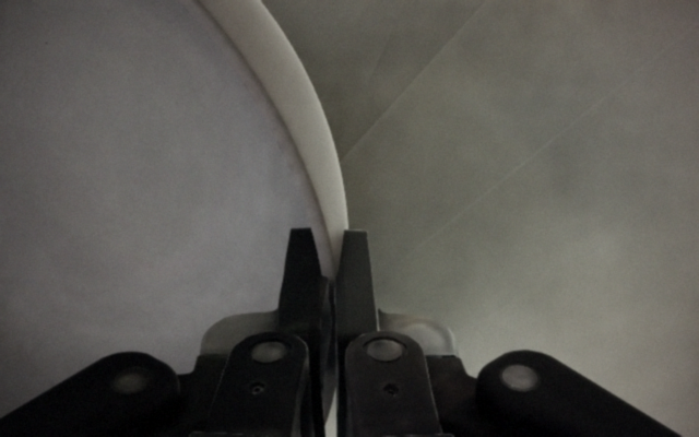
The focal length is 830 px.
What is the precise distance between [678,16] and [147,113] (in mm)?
166

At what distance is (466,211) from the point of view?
306mm

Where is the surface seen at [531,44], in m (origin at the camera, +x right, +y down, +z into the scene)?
(0.060, -0.057, 0.272)

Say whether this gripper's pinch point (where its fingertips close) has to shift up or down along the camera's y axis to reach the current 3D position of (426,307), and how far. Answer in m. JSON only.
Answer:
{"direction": "down", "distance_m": 0.024}

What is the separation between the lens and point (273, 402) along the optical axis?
10.9 centimetres

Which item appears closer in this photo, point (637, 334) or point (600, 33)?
point (600, 33)

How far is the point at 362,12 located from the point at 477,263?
105mm

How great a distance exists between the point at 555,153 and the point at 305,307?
17.8 centimetres

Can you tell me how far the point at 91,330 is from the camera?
0.791 feet

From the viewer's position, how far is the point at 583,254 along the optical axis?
0.31 m

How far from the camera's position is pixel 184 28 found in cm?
19.4

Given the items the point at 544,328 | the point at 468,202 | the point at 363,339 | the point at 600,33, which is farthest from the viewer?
the point at 544,328

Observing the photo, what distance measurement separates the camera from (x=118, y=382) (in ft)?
0.37

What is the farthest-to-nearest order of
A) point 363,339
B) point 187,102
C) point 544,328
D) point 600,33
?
point 544,328 → point 600,33 → point 187,102 → point 363,339

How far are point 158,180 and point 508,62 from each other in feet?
0.41

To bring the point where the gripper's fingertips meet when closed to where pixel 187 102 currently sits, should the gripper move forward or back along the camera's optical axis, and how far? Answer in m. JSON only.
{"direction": "forward", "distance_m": 0.040}

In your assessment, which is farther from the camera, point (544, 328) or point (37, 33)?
point (544, 328)

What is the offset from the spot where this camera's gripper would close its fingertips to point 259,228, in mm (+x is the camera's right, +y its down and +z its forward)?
(-20, -9, 49)

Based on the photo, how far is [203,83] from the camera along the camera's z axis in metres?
0.20

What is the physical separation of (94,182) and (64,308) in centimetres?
4.3

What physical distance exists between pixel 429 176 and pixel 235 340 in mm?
181

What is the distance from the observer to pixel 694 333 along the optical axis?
0.31 meters

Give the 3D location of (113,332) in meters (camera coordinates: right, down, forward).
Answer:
(-0.068, 0.033, 0.240)

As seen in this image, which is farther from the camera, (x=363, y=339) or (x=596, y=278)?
(x=596, y=278)

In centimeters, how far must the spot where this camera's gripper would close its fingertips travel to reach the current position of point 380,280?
16.5

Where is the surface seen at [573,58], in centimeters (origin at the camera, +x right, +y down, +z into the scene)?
(7.4, -5.2, 27.2)

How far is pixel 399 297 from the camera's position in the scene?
0.33 m
